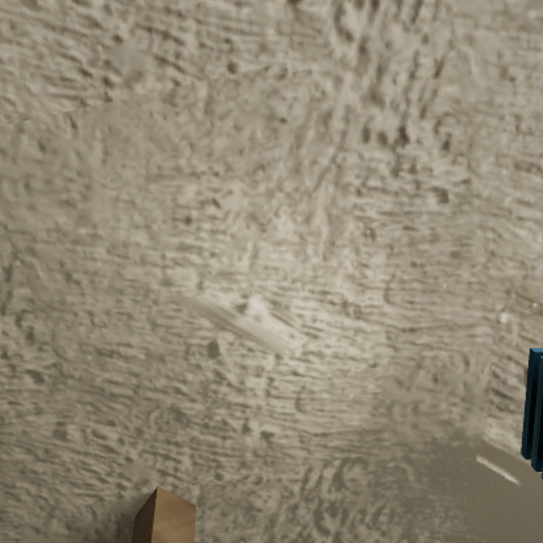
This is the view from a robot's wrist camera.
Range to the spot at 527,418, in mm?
118 mm.
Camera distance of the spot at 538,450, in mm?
114 mm.
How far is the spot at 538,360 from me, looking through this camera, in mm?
116 mm.
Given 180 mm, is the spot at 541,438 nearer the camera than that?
Yes.
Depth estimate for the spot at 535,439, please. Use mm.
115 mm.
